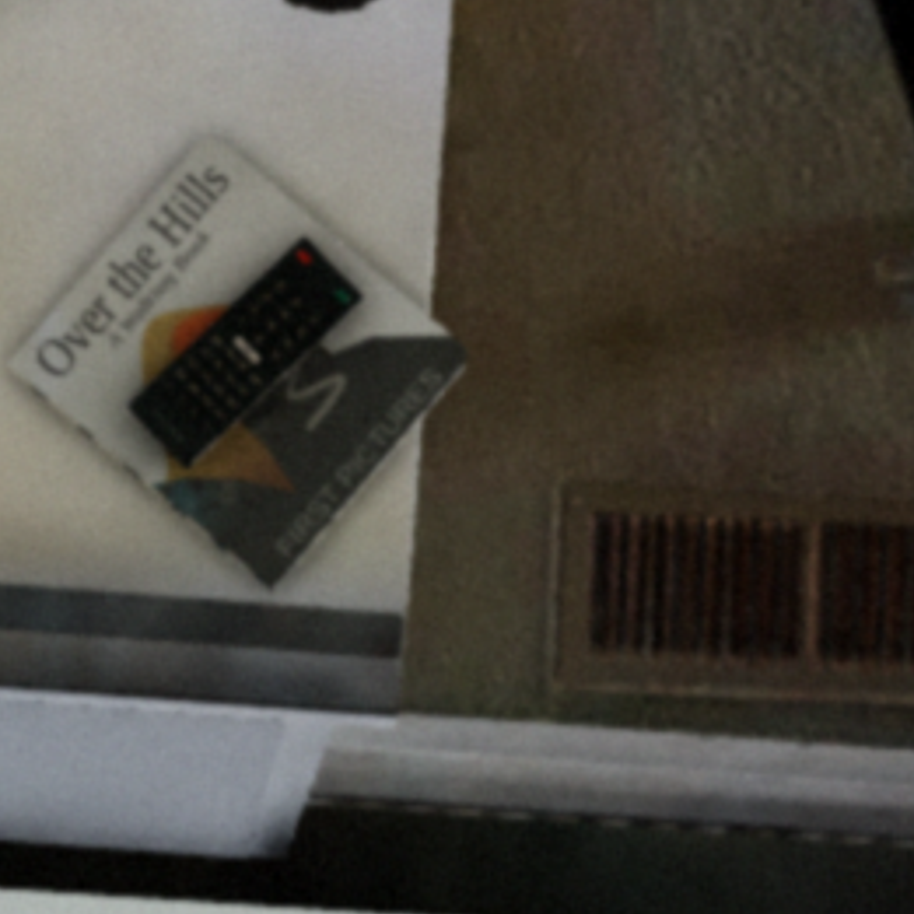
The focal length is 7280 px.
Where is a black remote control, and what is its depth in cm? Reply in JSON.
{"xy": [187, 386], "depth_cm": 373.6}
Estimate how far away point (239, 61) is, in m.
3.80
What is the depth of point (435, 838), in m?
4.82
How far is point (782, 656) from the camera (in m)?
4.85
